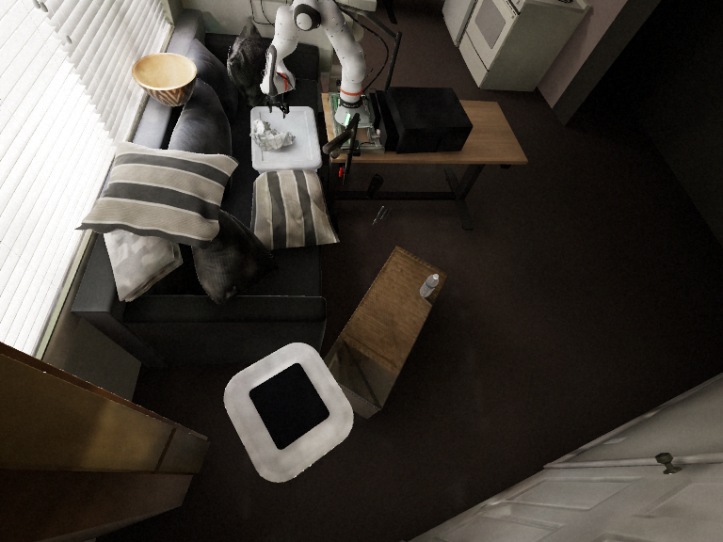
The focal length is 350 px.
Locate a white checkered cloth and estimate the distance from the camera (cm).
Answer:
(279, 139), 210.9 cm

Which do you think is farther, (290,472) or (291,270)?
(291,270)

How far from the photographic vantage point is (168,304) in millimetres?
1480

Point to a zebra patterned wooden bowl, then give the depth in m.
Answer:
(166, 79), 1.947 m

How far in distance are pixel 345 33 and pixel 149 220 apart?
4.009 ft

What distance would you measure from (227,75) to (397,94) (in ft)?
4.03

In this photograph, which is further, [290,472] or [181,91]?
[181,91]

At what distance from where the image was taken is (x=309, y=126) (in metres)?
2.30

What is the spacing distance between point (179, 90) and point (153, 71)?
0.27 m

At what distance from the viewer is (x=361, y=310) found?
192.7cm

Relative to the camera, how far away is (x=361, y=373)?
5.768ft

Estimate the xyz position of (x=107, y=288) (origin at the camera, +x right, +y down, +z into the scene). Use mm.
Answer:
(-979, 67, 1364)

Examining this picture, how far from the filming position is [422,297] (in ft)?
6.66

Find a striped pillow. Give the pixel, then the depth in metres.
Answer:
(148,191), 1.336 metres

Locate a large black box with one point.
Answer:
(422, 124)

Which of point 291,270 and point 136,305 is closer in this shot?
point 136,305

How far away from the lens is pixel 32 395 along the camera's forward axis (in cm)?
58.8

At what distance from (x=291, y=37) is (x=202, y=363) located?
1.75 meters

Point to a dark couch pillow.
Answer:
(226, 270)

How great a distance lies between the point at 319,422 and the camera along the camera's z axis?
1255 millimetres

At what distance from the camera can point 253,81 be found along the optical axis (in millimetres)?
2325

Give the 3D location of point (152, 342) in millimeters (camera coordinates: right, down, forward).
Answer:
(-970, 331, 1645)

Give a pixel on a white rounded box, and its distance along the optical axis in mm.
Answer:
[265, 413], 1238 mm
